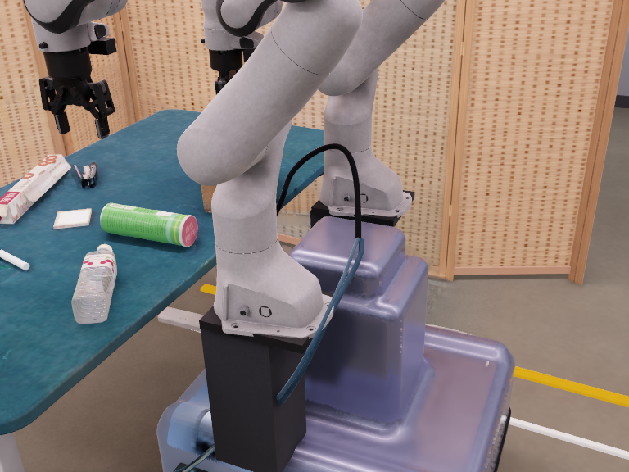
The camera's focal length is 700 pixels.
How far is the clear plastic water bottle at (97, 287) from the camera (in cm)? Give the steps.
Actual size: about 6.9 cm
Endpoints: (77, 283), (112, 291)
Size in the image = sqrt((112 - 77)^2 + (291 - 283)^2) = 36 px
Distance from the camera = focal length * actual size / size in the image = 700 * 6.9 / 36 = 134.2 cm
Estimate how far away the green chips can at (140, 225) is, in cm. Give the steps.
Actual size: about 6.5 cm
Endpoints: (139, 237), (144, 208)
Size in the image = sqrt((144 - 139)^2 + (237 - 208)^2) = 29 px
Distance from the camera = focal length * actual size / size in the image = 700 * 6.5 / 29 = 156.9 cm
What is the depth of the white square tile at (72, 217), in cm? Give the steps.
Actual size: about 8.1 cm
Endpoints: (54, 220), (90, 216)
Size in the image = sqrt((90 - 54)^2 + (220 - 216)^2) = 36 px
Distance from the camera = focal length * actual size / size in the image = 700 * 8.1 / 36 = 157.5 cm
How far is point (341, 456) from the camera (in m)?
1.431
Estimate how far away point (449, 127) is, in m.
2.503
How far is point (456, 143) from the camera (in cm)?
251.0
